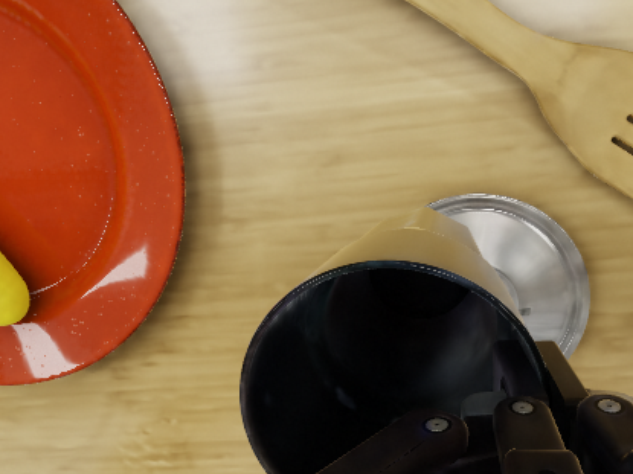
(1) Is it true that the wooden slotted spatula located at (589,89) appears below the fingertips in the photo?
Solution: no
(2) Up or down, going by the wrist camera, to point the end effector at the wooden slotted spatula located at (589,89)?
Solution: up
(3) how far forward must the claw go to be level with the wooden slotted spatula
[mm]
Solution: 149
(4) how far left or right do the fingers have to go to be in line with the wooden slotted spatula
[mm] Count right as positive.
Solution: +56
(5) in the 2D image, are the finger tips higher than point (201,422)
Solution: yes
